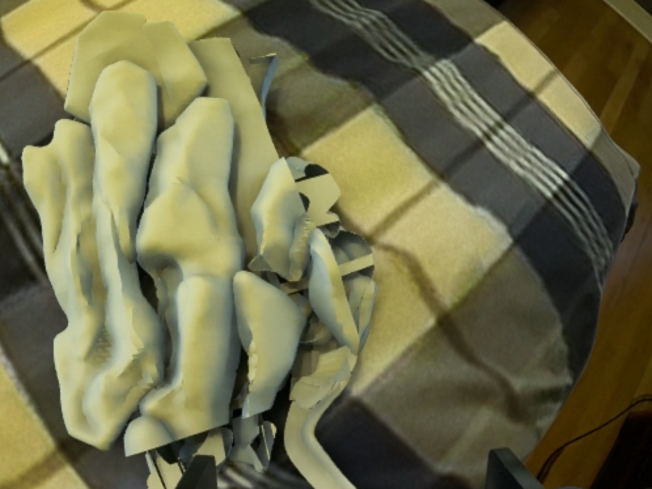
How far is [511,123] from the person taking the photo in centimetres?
38.9

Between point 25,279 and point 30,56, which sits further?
point 30,56

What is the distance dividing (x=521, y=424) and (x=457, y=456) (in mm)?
58

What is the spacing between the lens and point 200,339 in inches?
7.90

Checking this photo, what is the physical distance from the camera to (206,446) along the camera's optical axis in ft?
0.720

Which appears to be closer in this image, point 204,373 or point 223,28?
point 204,373

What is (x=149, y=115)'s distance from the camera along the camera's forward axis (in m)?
0.244

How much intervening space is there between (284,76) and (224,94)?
8.1 centimetres

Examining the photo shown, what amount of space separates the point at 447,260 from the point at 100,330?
227 millimetres

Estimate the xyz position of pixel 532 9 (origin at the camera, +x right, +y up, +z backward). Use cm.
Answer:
(75.4, 84.0, -143.5)

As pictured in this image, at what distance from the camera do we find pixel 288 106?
336 mm

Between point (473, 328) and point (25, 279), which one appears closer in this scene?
point (25, 279)

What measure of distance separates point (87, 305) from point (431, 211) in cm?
23.6

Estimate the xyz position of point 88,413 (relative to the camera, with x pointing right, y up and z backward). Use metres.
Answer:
(-0.114, -0.083, -0.197)

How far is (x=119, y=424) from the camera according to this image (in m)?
0.195

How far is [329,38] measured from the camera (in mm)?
370

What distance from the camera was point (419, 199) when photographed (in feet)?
1.091

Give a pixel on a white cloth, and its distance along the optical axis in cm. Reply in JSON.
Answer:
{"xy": [123, 195], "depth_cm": 21.6}
